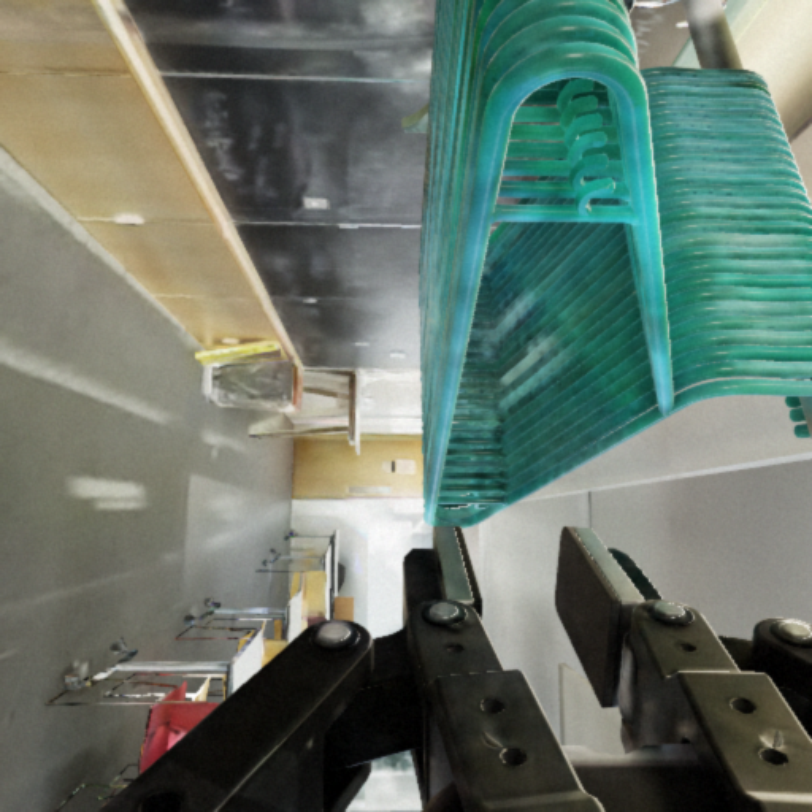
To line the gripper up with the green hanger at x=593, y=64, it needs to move 2.7cm to the right.
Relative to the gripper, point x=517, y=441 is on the right.
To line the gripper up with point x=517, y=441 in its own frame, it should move 7.0cm to the right and 6.8cm down.
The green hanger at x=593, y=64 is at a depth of 18.0cm.
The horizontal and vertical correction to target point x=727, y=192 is 17.5cm to the right and 9.9cm up.
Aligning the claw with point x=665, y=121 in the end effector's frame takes 14.9cm to the right and 14.3cm up.
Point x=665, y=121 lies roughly 36.7cm from the fingertips.
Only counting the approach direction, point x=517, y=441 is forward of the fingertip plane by 32.4cm.
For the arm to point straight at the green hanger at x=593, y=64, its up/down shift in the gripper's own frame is 11.7cm up.
